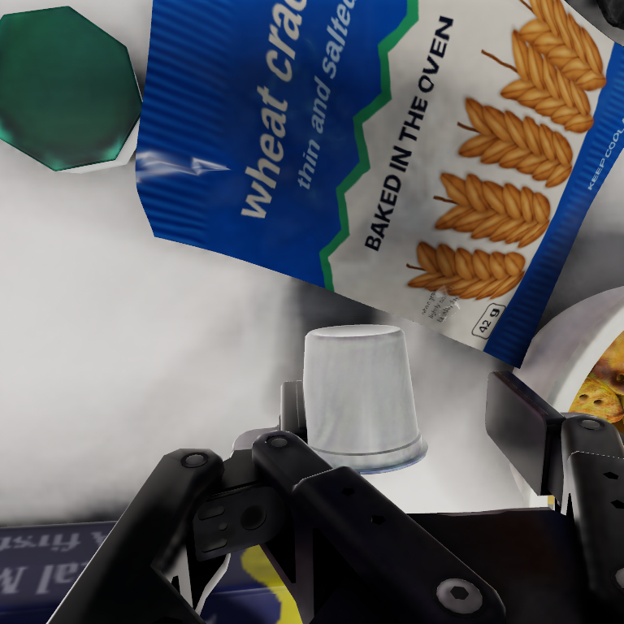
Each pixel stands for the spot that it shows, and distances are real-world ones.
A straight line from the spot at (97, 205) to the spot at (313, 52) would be 0.088 metres long.
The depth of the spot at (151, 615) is 0.071 metres.
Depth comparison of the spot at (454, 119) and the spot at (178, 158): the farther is the spot at (454, 119).
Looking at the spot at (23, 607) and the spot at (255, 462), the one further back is the spot at (23, 607).
